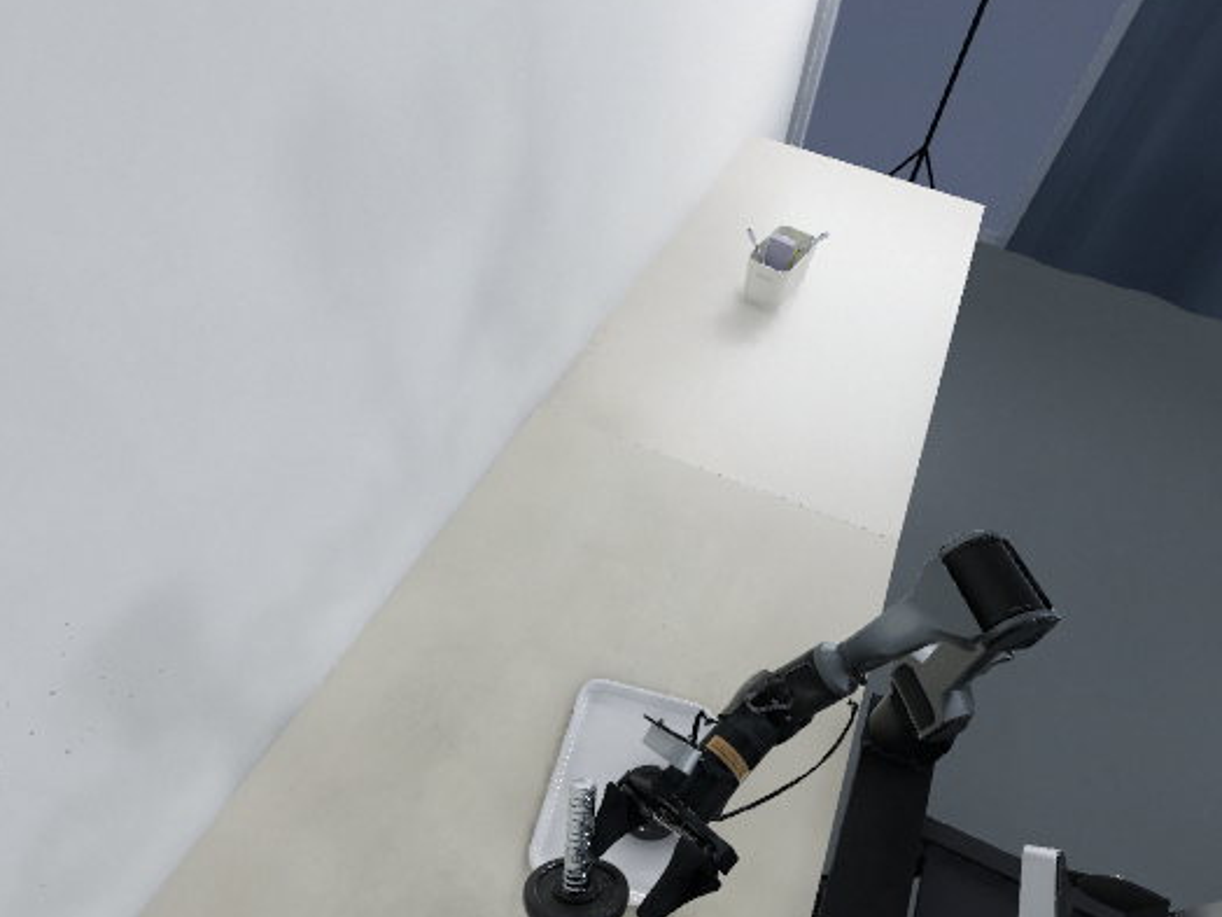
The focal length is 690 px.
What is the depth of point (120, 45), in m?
0.436
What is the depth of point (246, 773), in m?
0.854
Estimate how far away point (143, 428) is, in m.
0.551
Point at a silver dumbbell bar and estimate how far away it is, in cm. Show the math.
Pixel: (572, 876)
Endpoints: (576, 895), (583, 777)
Size in pixels = √((583 − 576)² + (895 − 777)²) = 118 px
Real size ≈ 10.2 cm
Distance = focal length × real size / size in pixels = 690 × 10.2 / 118 = 59.6 cm
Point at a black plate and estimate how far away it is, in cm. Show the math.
Pixel: (542, 887)
Endpoints: (522, 896), (629, 896)
Size in pixels = 629 − 522 = 107 px
Real size ≈ 9.3 cm
Distance = focal length × real size / size in pixels = 690 × 9.3 / 107 = 60.0 cm
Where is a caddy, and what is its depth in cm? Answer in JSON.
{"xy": [777, 292], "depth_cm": 154.2}
